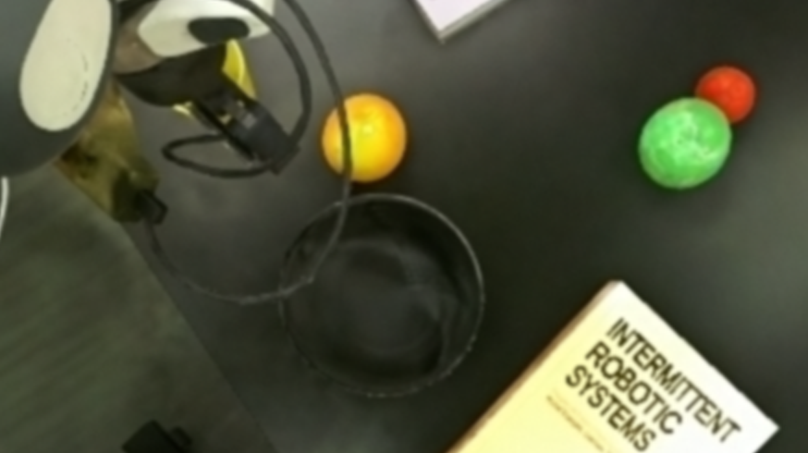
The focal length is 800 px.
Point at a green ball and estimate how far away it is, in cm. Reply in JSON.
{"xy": [669, 136], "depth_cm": 67.8}
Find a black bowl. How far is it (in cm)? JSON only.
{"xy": [375, 290], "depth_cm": 70.4}
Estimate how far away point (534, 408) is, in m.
0.692
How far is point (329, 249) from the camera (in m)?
0.427
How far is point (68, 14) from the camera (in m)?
0.338
